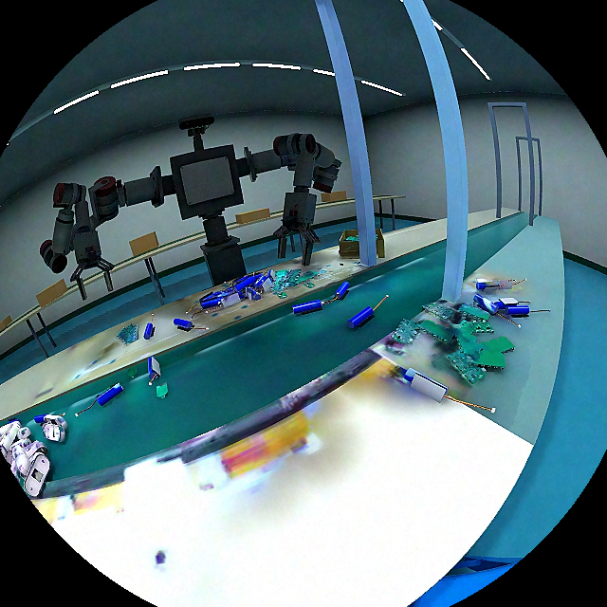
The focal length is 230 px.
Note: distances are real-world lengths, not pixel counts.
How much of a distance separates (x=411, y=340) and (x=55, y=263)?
105.2 centimetres

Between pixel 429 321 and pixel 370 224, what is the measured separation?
0.39m

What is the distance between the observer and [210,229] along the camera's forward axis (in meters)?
0.92

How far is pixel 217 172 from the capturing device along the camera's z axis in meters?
0.81

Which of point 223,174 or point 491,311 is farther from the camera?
point 223,174

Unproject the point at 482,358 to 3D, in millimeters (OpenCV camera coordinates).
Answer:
(291, 90, 292)

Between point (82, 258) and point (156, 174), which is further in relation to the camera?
point (156, 174)

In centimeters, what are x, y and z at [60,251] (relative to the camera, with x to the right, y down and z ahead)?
(-79.1, -16.8, 44.0)

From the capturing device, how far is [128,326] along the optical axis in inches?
23.80

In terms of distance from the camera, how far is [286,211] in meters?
0.61

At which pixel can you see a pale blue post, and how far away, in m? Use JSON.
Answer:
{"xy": [351, 104], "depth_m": 0.494}

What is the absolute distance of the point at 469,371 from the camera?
28.9 centimetres

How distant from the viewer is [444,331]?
0.38m

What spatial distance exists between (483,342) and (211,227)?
1014mm

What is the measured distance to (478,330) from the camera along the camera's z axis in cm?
36.0

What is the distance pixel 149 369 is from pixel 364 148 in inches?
31.71

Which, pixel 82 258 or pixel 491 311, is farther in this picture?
pixel 82 258

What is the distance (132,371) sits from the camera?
419mm
